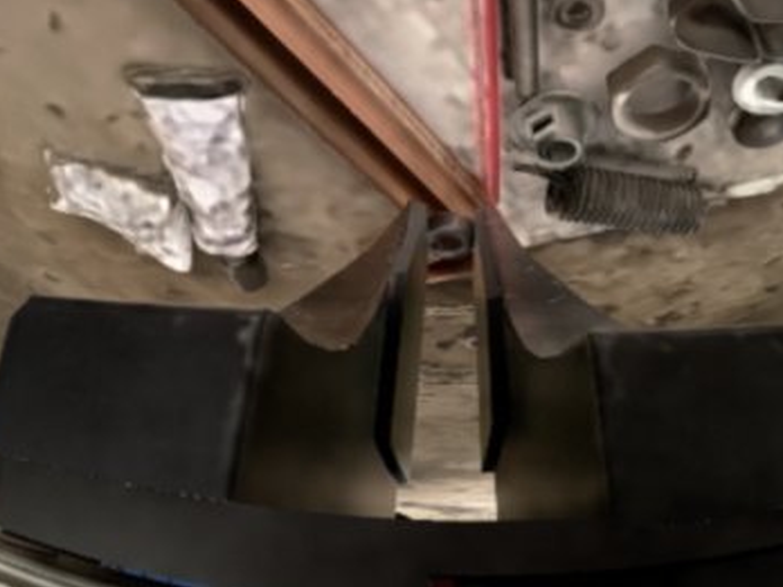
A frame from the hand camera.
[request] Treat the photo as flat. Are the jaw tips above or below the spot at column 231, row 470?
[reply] Above.
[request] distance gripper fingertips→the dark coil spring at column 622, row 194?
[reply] Around 5 cm.
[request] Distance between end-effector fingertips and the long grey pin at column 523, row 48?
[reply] Around 4 cm.
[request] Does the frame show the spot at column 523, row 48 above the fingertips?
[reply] Yes.
